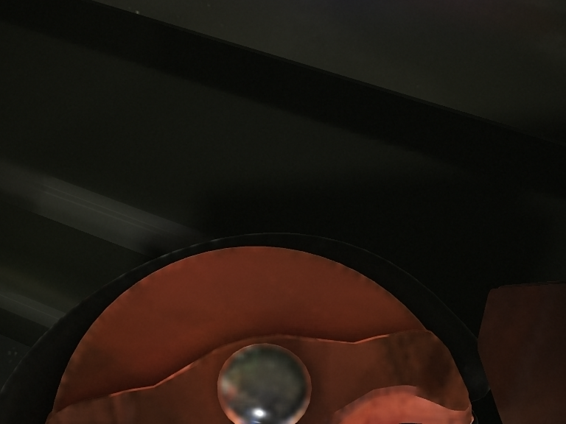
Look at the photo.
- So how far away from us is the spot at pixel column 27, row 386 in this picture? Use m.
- 0.116 m
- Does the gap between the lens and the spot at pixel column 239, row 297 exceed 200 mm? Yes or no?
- no
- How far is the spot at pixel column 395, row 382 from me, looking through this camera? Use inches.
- 4.0 in
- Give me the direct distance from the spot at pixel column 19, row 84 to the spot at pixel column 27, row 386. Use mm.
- 186 mm
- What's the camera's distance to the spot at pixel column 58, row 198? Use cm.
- 30.2 cm
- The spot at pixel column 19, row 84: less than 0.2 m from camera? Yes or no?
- no
